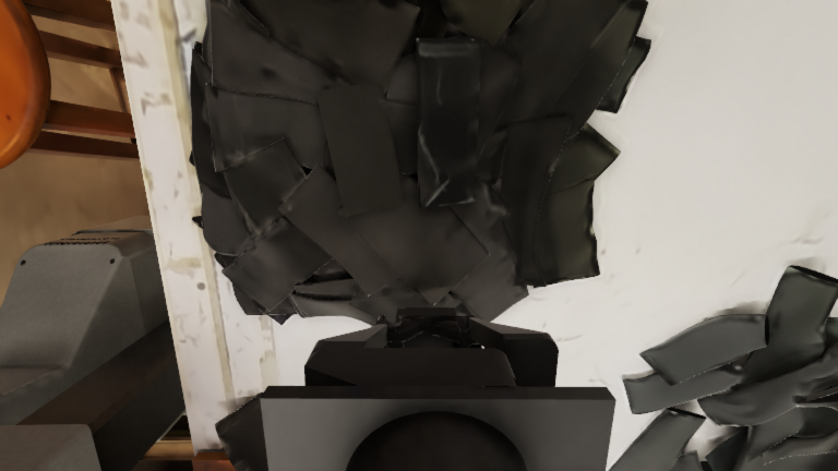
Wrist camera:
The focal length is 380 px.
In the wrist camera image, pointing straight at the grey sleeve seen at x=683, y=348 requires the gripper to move down.
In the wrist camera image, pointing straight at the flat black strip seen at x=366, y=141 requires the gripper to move up.
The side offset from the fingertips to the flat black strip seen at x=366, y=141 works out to 4.2 cm left.
